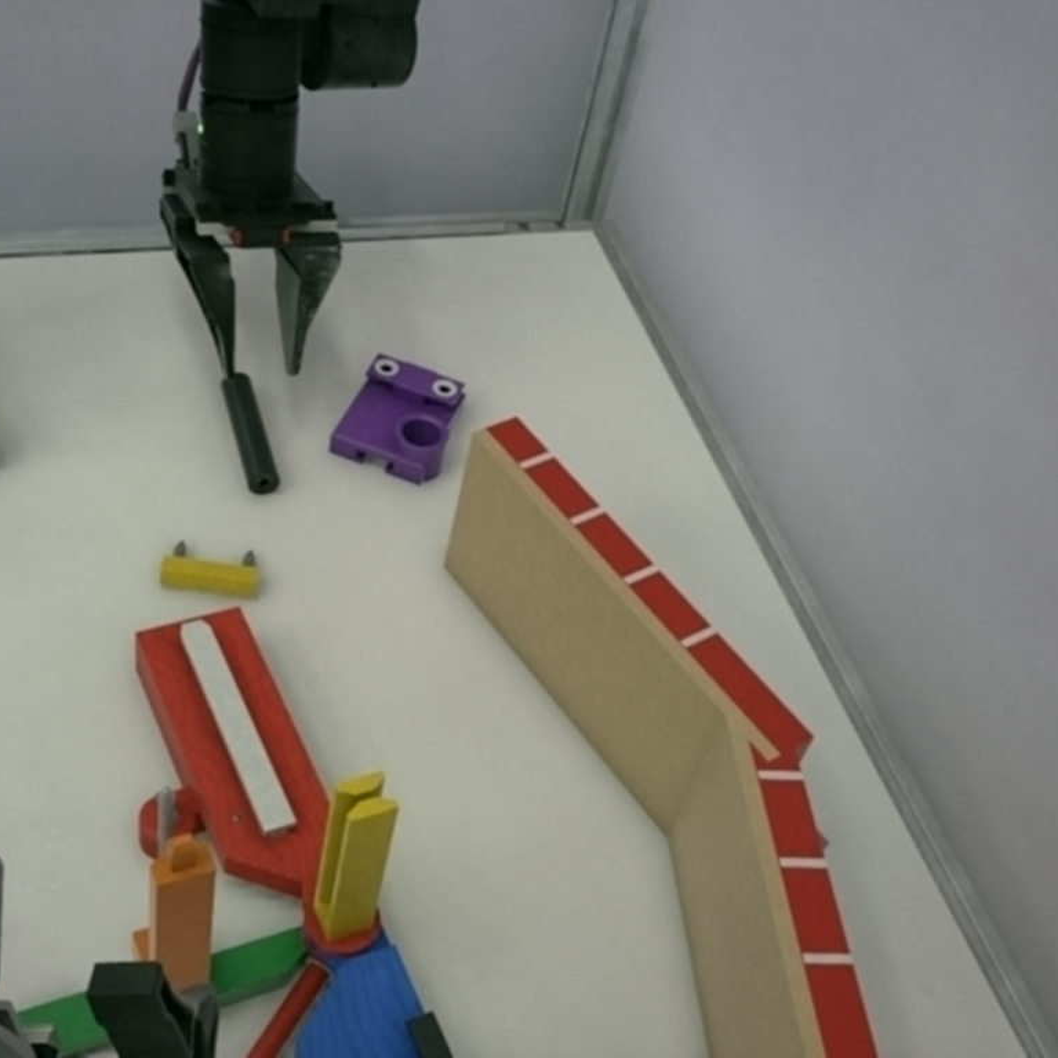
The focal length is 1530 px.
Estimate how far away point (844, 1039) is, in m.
0.612
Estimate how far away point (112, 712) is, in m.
0.807
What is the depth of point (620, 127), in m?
1.168
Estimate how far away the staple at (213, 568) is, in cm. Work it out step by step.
Physical span ≈ 5.4 cm
Endpoints: (162, 562), (257, 574)
Span in pixels = √((257 - 162)² + (574 - 562)²) = 96 px
Depth = focal length × physical span / span in pixels = 1530 × 5.4 / 96 = 86.1 cm
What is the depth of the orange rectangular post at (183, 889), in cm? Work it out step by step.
Physical span ≈ 2.7 cm
Endpoints: (149, 887), (215, 892)
Span in pixels = √((215 - 149)² + (892 - 887)²) = 66 px
Depth = focal length × physical span / span in pixels = 1530 × 2.7 / 66 = 62.6 cm
